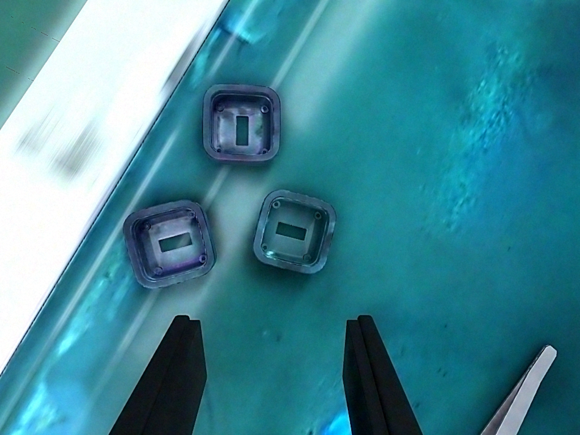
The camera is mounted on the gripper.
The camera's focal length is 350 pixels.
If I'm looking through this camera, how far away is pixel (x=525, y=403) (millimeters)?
165
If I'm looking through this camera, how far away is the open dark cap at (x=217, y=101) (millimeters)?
148
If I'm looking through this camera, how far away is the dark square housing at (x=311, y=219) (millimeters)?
156
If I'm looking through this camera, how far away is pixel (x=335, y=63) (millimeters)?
162
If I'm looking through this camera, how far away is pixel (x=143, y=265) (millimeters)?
137
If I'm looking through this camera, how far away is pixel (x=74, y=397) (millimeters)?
144
